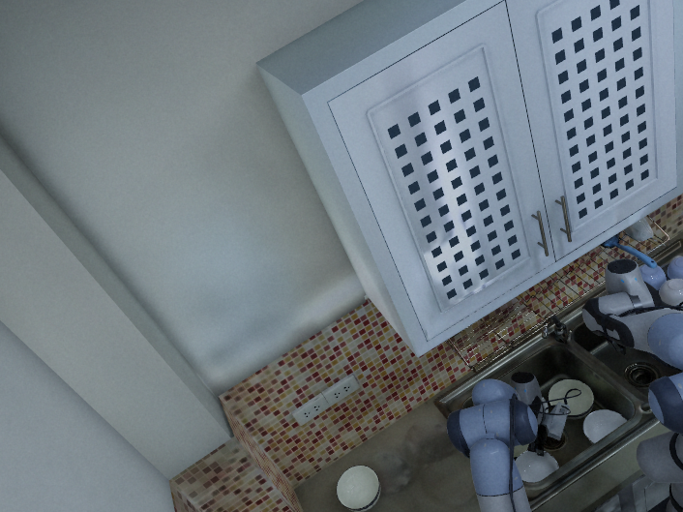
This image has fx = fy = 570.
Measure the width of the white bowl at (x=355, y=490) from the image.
Looks like 0.15 m.

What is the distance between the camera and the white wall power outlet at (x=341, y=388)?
The white wall power outlet at (x=341, y=388) sits about 1.93 m away.

